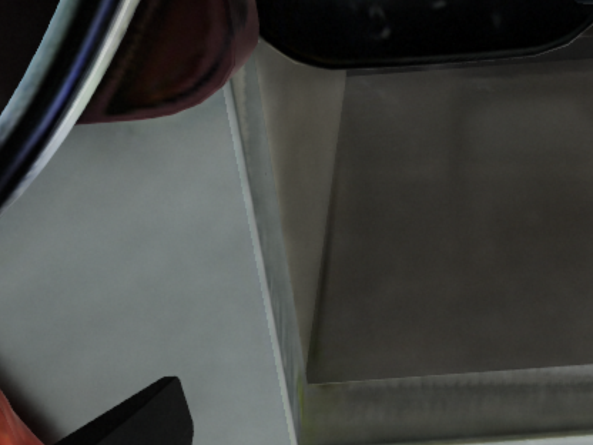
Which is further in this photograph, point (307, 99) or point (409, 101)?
point (409, 101)

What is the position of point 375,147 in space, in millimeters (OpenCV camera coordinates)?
(74, -69, 545)

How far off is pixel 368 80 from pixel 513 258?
0.524m

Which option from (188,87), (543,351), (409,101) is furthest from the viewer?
(409,101)

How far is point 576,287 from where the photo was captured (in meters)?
0.294

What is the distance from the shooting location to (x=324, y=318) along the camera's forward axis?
0.303 m

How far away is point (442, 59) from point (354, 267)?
0.506 feet

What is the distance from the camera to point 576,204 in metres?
0.383

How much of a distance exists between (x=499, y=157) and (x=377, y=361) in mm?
283

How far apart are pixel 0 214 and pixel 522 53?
18.8 cm

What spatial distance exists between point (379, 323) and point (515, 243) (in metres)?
0.114

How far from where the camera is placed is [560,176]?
0.431 m

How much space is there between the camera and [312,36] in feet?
0.726

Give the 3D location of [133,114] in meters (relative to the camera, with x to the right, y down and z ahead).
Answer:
(-0.029, -0.020, 0.115)

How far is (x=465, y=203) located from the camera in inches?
16.10

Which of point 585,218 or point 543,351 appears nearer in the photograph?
point 543,351

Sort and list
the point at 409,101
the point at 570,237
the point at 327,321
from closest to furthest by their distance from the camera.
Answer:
the point at 327,321 → the point at 570,237 → the point at 409,101

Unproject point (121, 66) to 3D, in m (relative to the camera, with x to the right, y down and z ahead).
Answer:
(-0.030, -0.027, 0.112)

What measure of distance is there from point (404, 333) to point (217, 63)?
202 millimetres

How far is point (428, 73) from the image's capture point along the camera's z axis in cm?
81.0

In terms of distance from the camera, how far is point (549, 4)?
0.703ft

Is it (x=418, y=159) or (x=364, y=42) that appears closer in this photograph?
(x=364, y=42)

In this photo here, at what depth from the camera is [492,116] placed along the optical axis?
1.947 feet
